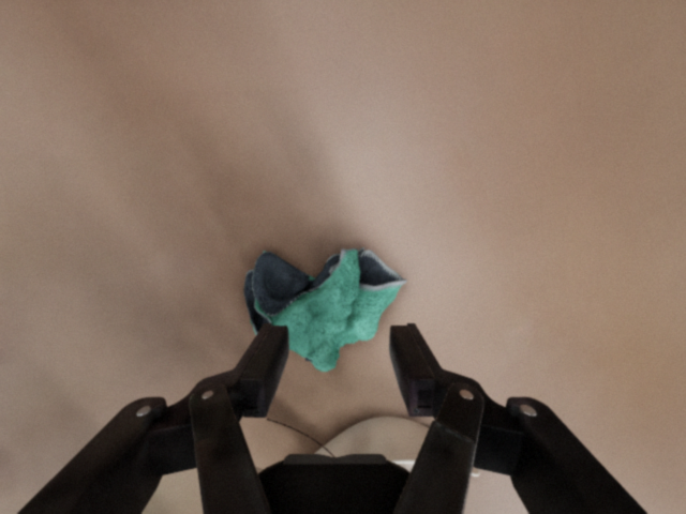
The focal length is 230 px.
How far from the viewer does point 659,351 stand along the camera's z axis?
258 millimetres

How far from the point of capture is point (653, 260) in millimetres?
234

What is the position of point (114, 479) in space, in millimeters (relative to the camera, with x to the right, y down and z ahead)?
(-64, 62, 64)

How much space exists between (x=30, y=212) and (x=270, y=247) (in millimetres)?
234

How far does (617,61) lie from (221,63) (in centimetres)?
33.5

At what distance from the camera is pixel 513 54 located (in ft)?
0.632

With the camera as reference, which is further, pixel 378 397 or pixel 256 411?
pixel 378 397

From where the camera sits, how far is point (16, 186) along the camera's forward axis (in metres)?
0.218

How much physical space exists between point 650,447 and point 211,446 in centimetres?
51.7

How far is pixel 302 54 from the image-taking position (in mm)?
193

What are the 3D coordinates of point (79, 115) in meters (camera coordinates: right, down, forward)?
(-0.233, -0.126, 0.204)

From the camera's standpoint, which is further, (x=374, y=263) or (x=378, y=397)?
(x=378, y=397)

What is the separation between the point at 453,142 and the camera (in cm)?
20.9

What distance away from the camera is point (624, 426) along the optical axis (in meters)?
0.283

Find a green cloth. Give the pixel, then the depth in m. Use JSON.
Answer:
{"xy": [346, 290], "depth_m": 0.212}

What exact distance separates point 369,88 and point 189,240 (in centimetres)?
22.1

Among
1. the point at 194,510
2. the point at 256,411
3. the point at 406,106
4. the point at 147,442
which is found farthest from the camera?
the point at 194,510

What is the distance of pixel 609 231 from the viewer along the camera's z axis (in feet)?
0.745
